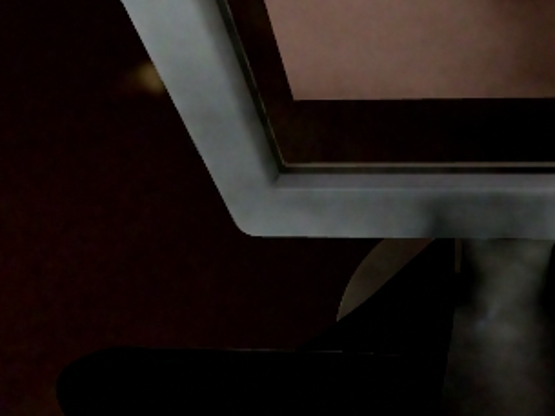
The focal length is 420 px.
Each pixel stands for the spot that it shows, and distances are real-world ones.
The distance of the point at 133,349 from the point at 219,48 is about two inches.
The point at 457,406 sits three inches from the camera.
The point at 144,166 sits eight inches from the camera.
